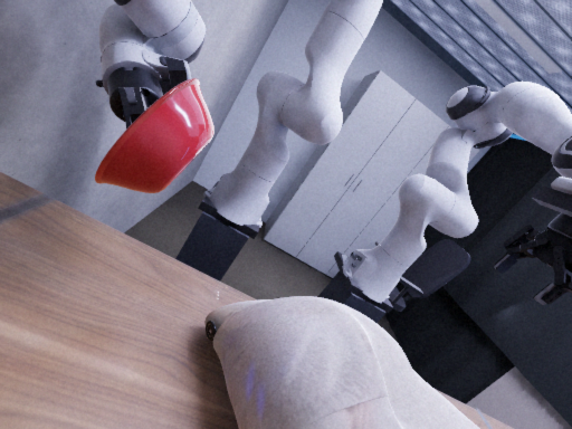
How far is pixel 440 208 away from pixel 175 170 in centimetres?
70.5

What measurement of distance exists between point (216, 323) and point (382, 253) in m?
0.60

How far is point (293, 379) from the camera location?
10.36 inches

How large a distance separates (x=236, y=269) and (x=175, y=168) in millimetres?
1932

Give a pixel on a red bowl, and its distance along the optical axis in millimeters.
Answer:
(135, 168), 261 millimeters

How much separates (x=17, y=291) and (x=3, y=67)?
463mm

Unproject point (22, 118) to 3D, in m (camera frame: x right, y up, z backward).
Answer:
(-0.581, 0.211, -0.591)

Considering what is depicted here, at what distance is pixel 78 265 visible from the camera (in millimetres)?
370

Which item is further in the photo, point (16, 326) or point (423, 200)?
point (423, 200)

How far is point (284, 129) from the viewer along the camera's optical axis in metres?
0.71

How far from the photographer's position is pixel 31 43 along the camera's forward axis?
0.52 meters

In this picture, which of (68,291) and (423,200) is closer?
(68,291)

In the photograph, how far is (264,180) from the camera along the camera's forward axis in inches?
27.21

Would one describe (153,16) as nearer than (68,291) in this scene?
No

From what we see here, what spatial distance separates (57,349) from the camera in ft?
0.91

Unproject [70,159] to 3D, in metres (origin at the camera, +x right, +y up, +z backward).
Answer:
(-0.660, 0.170, -0.822)

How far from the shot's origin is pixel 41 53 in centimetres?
54.7

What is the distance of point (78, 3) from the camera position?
1.846 feet
